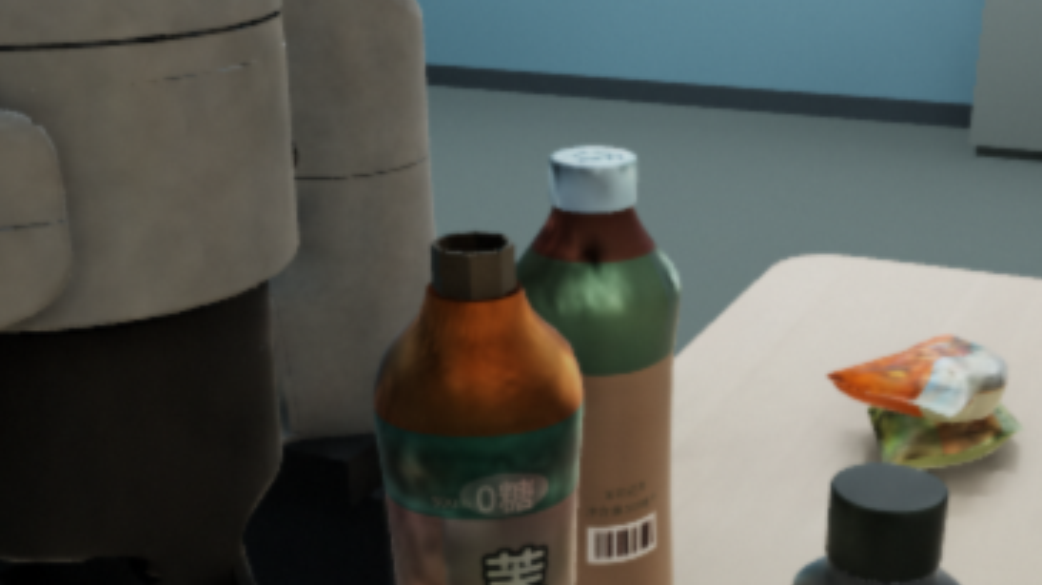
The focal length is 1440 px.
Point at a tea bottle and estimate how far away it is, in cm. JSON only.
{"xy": [512, 497], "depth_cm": 42.1}
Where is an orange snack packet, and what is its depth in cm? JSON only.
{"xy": [963, 372], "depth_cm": 77.1}
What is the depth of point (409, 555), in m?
0.437
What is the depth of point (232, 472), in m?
0.279
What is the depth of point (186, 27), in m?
0.235
